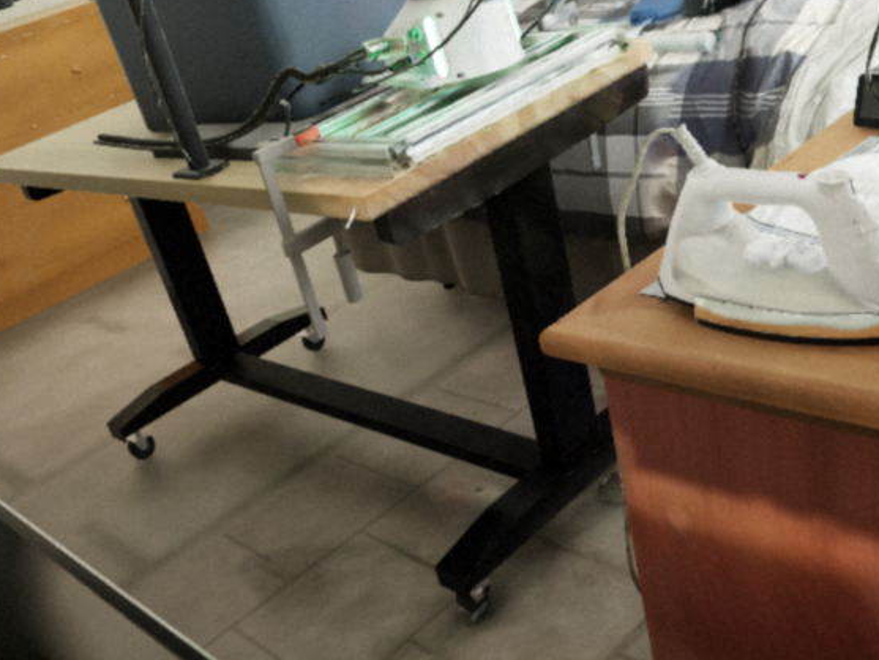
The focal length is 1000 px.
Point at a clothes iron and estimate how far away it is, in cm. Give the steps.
Pixel: (849, 307)
Edge pixels: (781, 342), (831, 169)
Apparent size = sqrt((831 - 781)^2 + (342 - 169)^2) = 180 px
Physical size: about 14.3 cm
Distance from the camera = focal length * physical size / apparent size = 1000 * 14.3 / 180 = 79.4 cm
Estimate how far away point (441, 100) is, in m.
1.34
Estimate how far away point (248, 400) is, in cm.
247.4
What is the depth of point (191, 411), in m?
2.50
